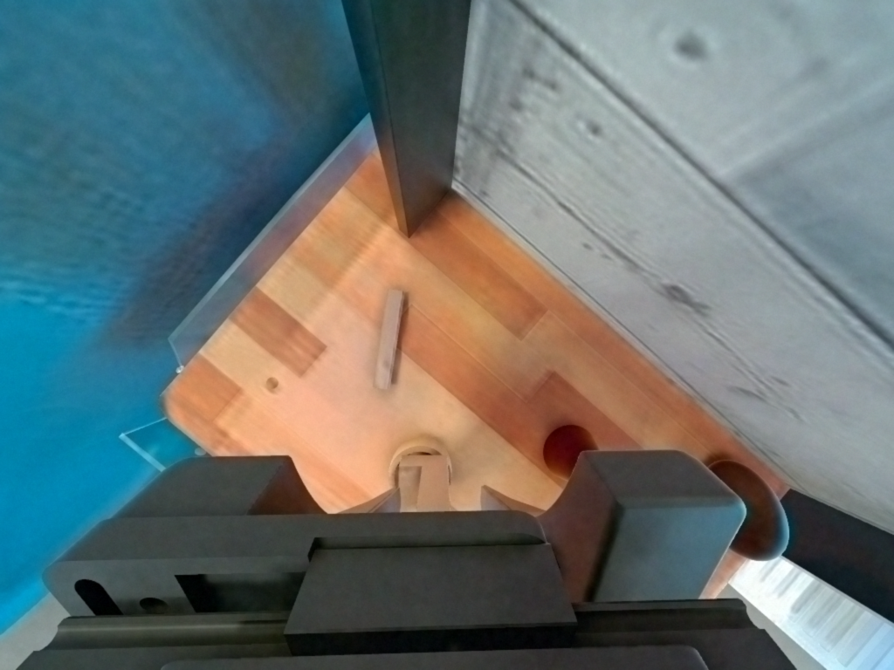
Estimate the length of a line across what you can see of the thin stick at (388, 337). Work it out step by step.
Physical size ≈ 6.6 cm
Edges: (381, 389), (396, 289)
Size in pixels = sqrt((396 - 381)^2 + (389 - 289)^2) = 101 px
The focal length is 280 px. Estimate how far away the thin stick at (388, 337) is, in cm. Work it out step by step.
Distance from the camera = focal length * physical size / size in pixels = 280 * 6.6 / 101 = 18.3 cm
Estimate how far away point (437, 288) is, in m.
0.196
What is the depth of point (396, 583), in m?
0.031
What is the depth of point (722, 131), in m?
0.068
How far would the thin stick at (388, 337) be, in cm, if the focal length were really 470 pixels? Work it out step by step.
Distance from the camera = focal length * physical size / size in pixels = 470 * 6.6 / 101 = 30.7 cm
